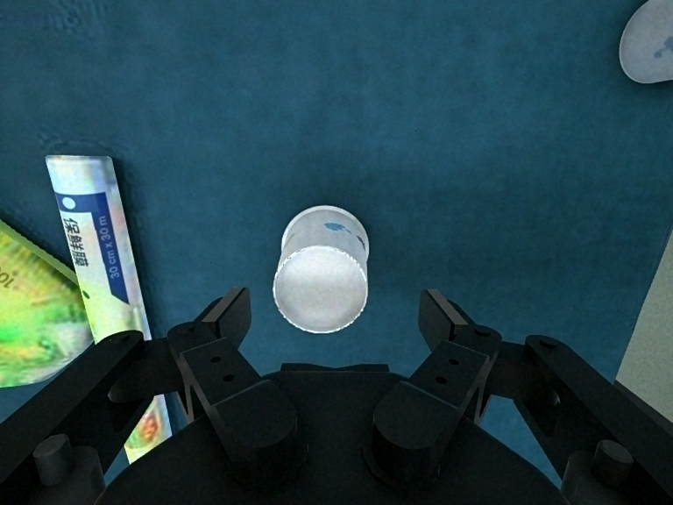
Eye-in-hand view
<question>Which is farther from the spot the photo was taken from, the white paper cup near 319,304 or the point at 472,239?</question>
<answer>the point at 472,239</answer>
<question>Which is farther from the spot the photo was taken from, the point at 635,39 or the point at 520,345?</question>
<answer>the point at 635,39</answer>
<question>Which is farther from the spot the photo was taken from, the point at 102,233 or the point at 563,465?</question>
<answer>the point at 102,233</answer>
<question>So is the point at 246,30 further from the camera than 30 cm, would you say? Yes or no?</question>
<answer>no</answer>
<question>Could you estimate how far the point at 352,118 is from the camera? In cm, please.</question>
<answer>about 21.2 cm</answer>
<question>How far are the point at 563,465 and the white paper cup near 319,304 from each other? In cm, please.</question>
<answer>about 11.9 cm</answer>
<question>need distance the point at 472,239 to the point at 635,39
In cm, please.</question>
<answer>about 16.2 cm</answer>
